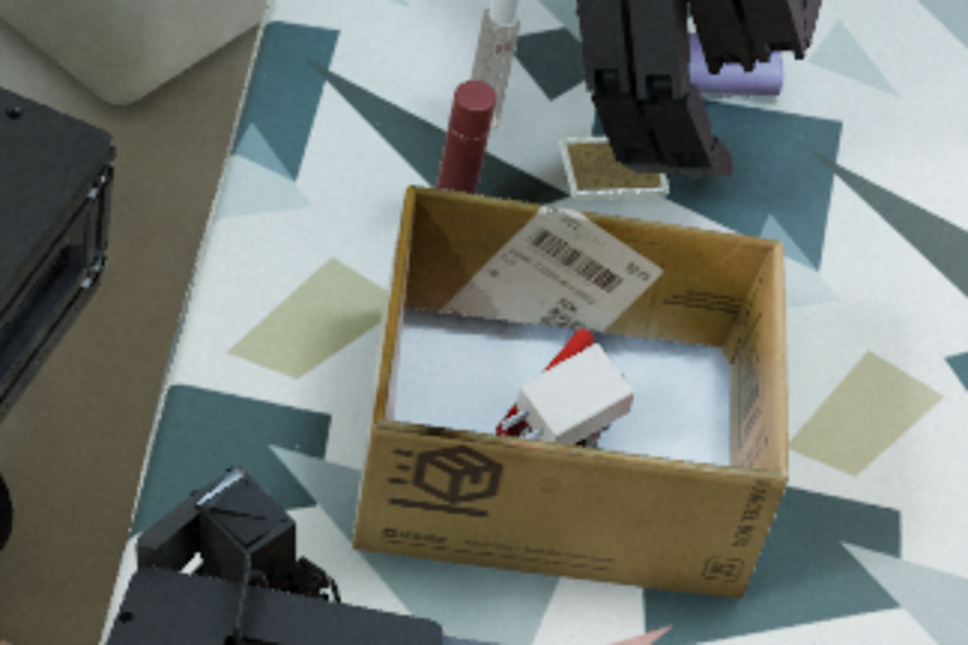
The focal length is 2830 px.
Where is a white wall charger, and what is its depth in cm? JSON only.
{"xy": [593, 386], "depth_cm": 142.3}
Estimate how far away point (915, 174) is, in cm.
166.3
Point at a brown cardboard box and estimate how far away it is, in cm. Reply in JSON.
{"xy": [706, 291], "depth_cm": 148.2}
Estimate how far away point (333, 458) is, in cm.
143.9
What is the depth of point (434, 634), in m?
1.035
